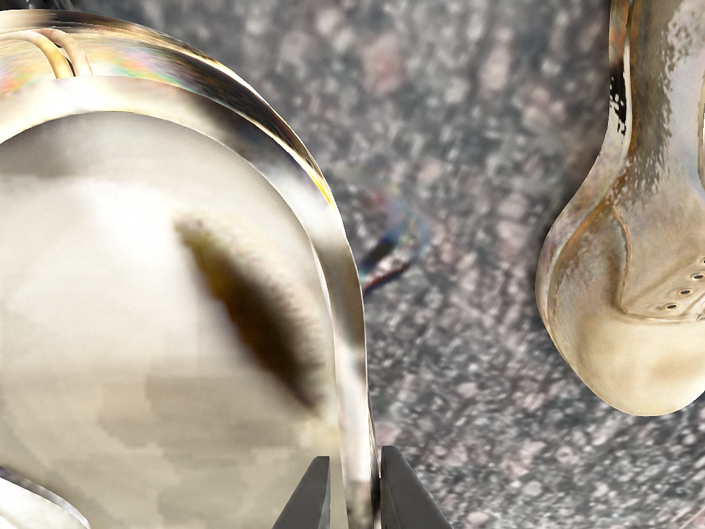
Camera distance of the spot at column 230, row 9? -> Somewhere near 20.4 cm.
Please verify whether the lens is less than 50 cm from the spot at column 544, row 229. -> yep
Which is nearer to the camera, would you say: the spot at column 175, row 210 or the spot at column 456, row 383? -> Closer: the spot at column 175, row 210
